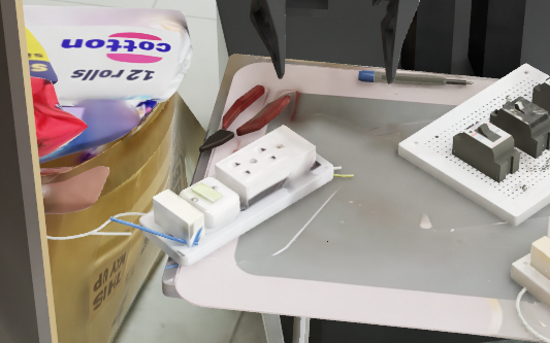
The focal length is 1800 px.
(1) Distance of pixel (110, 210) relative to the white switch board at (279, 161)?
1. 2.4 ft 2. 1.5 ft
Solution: 2.
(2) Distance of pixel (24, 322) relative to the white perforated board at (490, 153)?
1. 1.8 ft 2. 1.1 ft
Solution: 1.
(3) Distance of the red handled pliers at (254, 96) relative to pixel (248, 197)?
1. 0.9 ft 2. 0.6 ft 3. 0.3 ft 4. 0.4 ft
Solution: 2.
